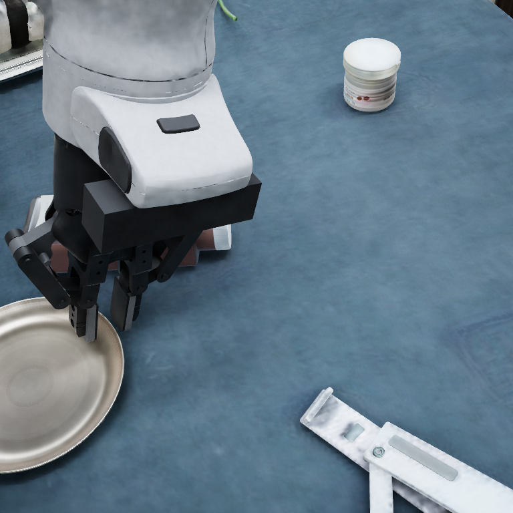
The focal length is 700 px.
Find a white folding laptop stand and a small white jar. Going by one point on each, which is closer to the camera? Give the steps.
White folding laptop stand: pixel (415, 467), depth ≈ 41.8 cm
Small white jar: pixel (354, 91), depth ≈ 65.7 cm
Compare the depths: 41.8 < 65.7
Answer: white folding laptop stand
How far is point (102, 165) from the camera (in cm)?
34.6
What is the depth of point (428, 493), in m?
0.404
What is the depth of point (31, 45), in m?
0.780
